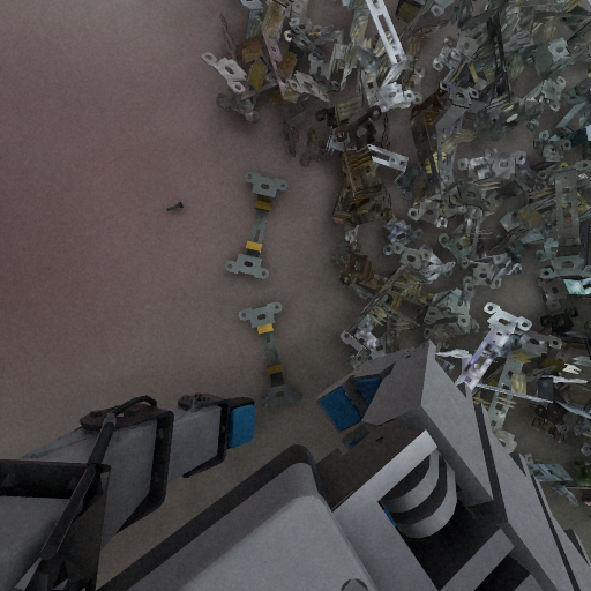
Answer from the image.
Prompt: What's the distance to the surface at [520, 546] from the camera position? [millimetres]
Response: 64 millimetres

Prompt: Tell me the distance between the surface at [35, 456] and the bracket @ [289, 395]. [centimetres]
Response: 15 centimetres

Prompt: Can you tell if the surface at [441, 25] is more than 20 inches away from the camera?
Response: No

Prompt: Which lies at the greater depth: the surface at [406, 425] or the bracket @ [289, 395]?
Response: The bracket @ [289, 395]

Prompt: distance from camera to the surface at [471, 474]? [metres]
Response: 0.07 metres

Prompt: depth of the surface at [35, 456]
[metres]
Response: 0.09 metres

